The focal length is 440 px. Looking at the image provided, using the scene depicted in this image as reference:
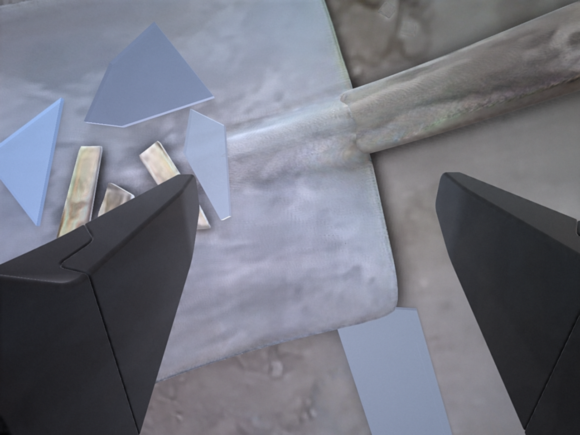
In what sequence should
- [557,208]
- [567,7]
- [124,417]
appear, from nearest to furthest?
[124,417] → [567,7] → [557,208]

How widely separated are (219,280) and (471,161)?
161mm

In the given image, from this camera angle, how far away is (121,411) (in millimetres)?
72

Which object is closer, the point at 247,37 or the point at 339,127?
the point at 339,127

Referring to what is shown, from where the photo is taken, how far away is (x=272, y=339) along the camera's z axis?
0.802 feet

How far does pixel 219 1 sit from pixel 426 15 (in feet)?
0.401

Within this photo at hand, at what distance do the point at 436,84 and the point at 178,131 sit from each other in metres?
0.147

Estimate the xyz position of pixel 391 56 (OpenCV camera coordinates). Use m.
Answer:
(0.060, -0.096, 0.262)

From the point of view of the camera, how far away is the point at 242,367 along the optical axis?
0.306 metres

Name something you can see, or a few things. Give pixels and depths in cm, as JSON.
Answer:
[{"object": "small yellowish strip", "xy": [84, 177], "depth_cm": 25.2}, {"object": "pointed flat shard", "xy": [199, 149], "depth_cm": 24.7}, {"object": "triangular shard", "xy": [26, 155], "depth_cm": 25.3}]

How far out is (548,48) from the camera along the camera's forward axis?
20.7 centimetres

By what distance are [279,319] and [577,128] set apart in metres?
0.194

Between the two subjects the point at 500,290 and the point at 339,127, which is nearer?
the point at 500,290

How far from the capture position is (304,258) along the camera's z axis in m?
0.256

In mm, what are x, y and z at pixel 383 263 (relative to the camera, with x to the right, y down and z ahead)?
(55, 27, 258)

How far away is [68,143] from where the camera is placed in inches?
10.21

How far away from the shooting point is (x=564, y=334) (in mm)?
68

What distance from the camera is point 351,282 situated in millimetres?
256
